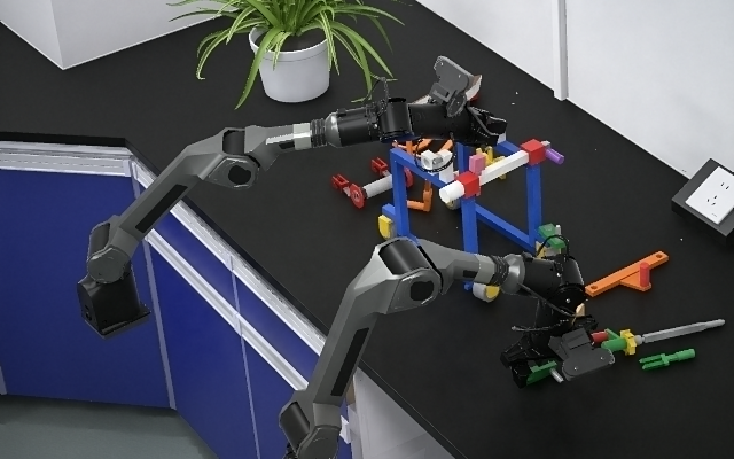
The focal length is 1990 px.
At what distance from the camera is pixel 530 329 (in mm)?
2879

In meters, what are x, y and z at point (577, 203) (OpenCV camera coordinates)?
(0.369, -0.045, 3.485)

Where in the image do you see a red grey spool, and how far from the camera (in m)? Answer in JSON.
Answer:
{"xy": [358, 195], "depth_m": 3.513}

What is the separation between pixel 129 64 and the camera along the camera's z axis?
4.052 m

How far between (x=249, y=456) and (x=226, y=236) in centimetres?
55.3

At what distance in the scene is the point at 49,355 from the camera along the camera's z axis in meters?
4.176

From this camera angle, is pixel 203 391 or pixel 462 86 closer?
pixel 462 86

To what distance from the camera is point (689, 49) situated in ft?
11.114

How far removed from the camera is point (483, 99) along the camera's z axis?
3.819 meters

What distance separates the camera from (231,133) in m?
3.195

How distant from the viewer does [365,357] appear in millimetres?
3159

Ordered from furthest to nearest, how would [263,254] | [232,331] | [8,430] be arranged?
[8,430] → [232,331] → [263,254]

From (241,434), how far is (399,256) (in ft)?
3.926

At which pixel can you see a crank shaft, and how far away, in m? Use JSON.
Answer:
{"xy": [619, 343], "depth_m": 3.089}

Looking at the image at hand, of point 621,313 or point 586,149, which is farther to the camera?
point 586,149

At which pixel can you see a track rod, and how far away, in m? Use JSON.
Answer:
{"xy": [638, 271], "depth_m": 3.285}

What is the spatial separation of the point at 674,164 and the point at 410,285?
3.246 feet

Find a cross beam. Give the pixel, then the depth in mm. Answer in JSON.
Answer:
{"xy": [517, 160], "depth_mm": 3218}

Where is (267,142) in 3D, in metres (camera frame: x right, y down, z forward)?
(-0.157, -0.137, 3.142)

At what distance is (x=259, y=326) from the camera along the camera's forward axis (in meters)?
3.547

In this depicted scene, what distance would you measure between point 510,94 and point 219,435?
0.893 m

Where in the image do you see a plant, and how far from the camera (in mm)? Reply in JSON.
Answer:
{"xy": [304, 41], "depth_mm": 3847}
